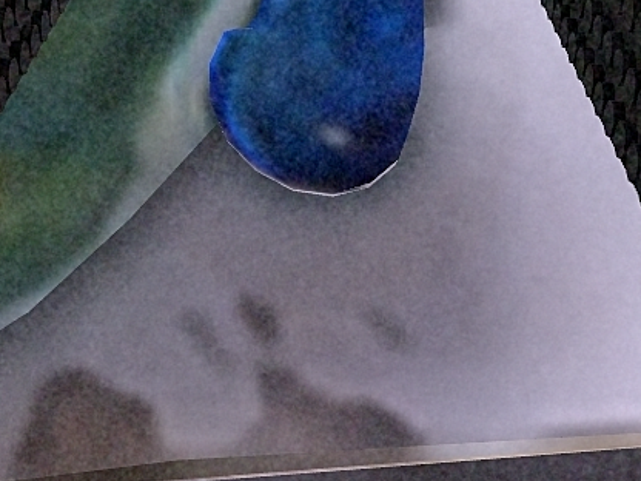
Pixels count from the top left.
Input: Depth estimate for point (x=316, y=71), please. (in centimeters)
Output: Approx. 17.1 cm.
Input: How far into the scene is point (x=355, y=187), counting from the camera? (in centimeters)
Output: Approx. 17.7 cm.
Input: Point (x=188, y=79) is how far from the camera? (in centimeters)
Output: Approx. 18.0 cm.
